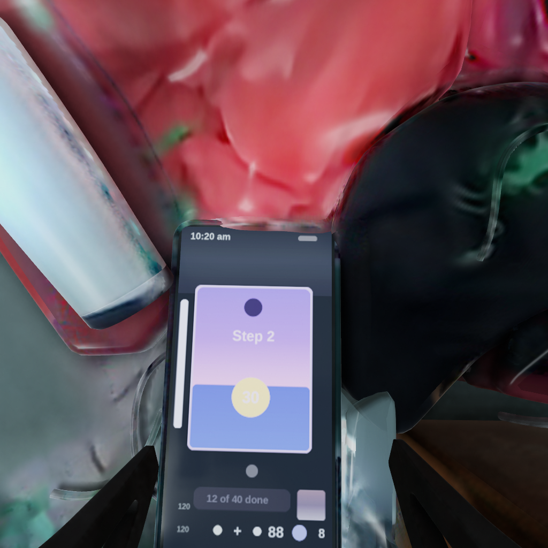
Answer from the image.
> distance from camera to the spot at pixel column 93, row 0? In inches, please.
The spot at pixel column 93, row 0 sits about 3.9 inches away.
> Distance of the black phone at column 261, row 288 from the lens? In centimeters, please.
About 12.0 centimeters from the camera.
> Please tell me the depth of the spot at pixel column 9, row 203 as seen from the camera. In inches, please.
The spot at pixel column 9, row 203 sits about 3.1 inches away.
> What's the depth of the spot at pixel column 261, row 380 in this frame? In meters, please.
Around 0.116 meters.
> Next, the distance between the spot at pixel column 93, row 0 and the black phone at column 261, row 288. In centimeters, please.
Just about 13.0 centimeters.
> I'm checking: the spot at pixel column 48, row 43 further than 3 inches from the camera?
Yes.
